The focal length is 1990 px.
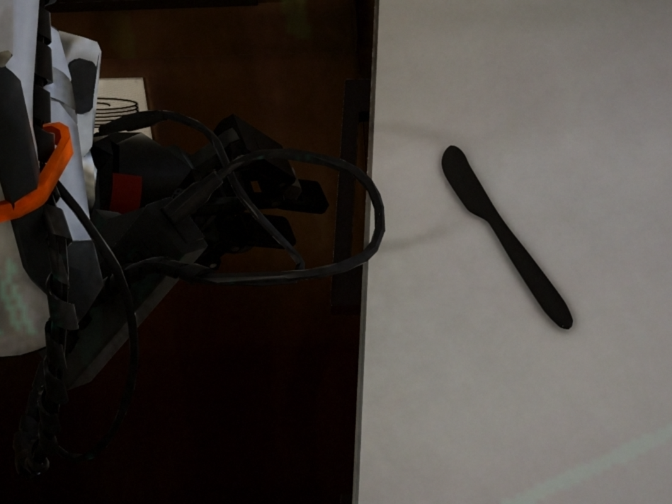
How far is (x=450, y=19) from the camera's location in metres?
1.239

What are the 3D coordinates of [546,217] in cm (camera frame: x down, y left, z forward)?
(-1.9, -11.6, 110.1)

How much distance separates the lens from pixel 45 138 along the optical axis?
0.875 meters

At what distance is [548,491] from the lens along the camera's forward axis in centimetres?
95.9

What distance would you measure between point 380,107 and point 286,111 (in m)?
0.411

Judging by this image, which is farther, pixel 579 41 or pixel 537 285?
pixel 579 41

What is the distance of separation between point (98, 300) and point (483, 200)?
22.1 centimetres

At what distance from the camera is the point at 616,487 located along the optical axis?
3.145 ft

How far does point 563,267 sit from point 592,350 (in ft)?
0.208

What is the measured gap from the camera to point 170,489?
1909mm

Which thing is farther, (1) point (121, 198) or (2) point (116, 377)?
(2) point (116, 377)

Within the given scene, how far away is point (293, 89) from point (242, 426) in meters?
0.402

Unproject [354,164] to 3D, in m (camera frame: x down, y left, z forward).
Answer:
(-0.057, -0.012, 1.307)

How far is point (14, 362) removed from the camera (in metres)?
1.795

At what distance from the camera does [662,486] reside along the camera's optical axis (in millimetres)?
958

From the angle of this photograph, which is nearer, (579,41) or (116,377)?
(579,41)

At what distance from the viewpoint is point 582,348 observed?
1027mm
